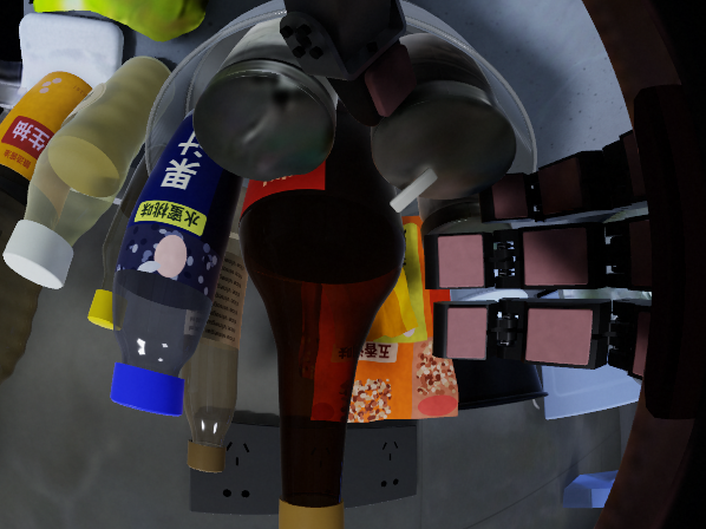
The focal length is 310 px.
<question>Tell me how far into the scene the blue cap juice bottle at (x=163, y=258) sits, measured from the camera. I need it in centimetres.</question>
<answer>About 13.1 centimetres from the camera.</answer>
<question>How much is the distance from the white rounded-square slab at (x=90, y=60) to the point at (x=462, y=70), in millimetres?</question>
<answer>About 255 millimetres.</answer>
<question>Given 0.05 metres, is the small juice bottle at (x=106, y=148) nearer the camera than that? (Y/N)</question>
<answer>N</answer>
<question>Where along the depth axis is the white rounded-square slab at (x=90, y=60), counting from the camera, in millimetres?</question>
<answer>Estimated at 137 millimetres.</answer>
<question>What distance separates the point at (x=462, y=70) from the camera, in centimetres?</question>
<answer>Approximately 11.7 centimetres.</answer>
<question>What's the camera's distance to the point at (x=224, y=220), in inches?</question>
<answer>About 6.6 inches from the camera.</answer>
